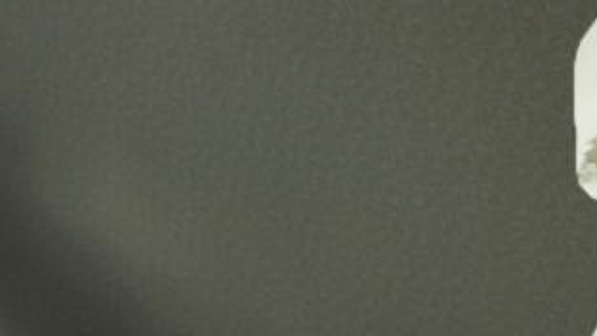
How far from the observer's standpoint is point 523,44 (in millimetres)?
1585

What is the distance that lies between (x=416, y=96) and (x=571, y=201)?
22.5cm

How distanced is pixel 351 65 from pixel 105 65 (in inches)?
18.22

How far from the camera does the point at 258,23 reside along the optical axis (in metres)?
1.837

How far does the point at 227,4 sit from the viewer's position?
1.856m

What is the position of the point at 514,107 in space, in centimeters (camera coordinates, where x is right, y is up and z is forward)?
(24.5, 6.8, 163.6)

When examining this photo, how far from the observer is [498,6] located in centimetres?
158.2

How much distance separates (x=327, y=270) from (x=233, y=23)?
0.368 metres

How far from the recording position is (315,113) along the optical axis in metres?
1.849

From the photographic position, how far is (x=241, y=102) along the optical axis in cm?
193.0

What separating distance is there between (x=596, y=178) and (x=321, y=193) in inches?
61.32

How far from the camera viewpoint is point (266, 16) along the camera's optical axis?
1.821 meters

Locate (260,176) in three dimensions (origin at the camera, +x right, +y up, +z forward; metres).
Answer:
(-0.052, -0.012, 1.979)

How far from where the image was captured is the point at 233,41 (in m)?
1.882

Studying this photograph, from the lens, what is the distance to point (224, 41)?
6.212 feet

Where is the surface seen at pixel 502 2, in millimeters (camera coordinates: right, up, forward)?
(223, 180, 1576)

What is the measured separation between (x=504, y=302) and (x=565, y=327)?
87 millimetres
